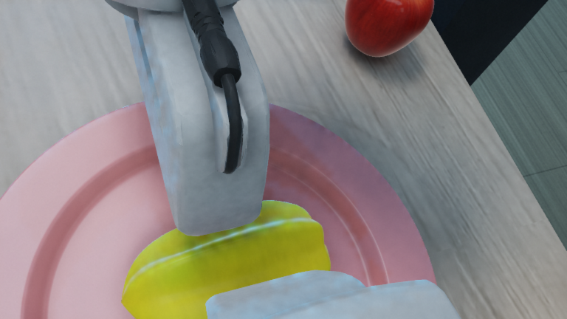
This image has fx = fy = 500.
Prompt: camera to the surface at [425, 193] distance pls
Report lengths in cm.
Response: Approximately 40.3 cm

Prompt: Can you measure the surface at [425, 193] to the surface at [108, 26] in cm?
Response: Approximately 29.6 cm

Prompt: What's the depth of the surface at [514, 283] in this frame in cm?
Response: Approximately 38.2 cm

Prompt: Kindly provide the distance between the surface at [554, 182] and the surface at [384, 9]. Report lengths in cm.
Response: Approximately 116.9 cm

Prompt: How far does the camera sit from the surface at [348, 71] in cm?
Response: Approximately 44.9 cm

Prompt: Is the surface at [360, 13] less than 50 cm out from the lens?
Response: Yes

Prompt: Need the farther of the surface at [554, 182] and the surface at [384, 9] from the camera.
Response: The surface at [554, 182]

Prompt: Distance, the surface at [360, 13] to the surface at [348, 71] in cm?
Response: Approximately 5.5 cm

